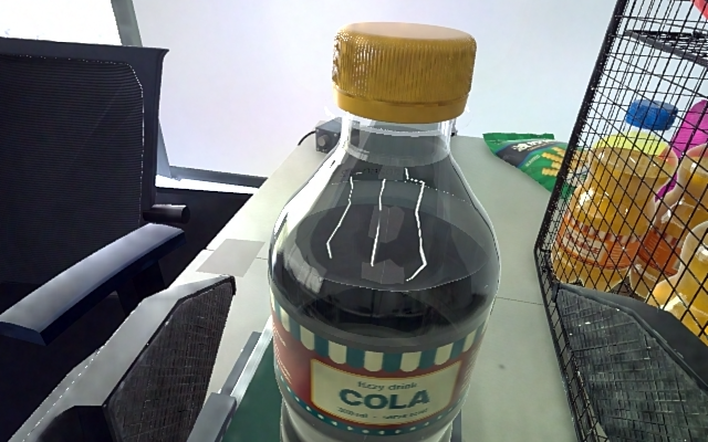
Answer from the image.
Input: Work out how far the black wire rack @ column 674, row 51 is from the camera's viewpoint.
1) 41 cm 2) 22 cm 3) 77 cm
Output: 2)
Input: Depth-wise, the spot at pixel column 596, row 83 or the cola bottle @ column 414, row 328: which comes first?
1) the cola bottle @ column 414, row 328 2) the spot at pixel column 596, row 83
Output: 1)
Input: whether the spot at pixel column 215, row 198 is farther from the viewer than the spot at pixel column 670, row 385
1) No 2) Yes
Output: 2)
Input: Which one's nearer, the spot at pixel column 159, row 369 or the spot at pixel column 142, row 216?
1) the spot at pixel column 159, row 369 2) the spot at pixel column 142, row 216
Output: 1)
Input: Estimate the true distance between the cola bottle @ column 414, row 328 and the black wire rack @ column 674, row 51.
1) 12 cm 2) 90 cm 3) 24 cm 4) 46 cm
Output: 3)
Input: How far is the spot at pixel column 157, row 91 from me, looking through this camera?
1) 30 cm 2) 64 cm
Output: 2)
Input: What's the depth to the spot at pixel column 158, row 413?
1) 4 cm 2) 7 cm
Output: 2)
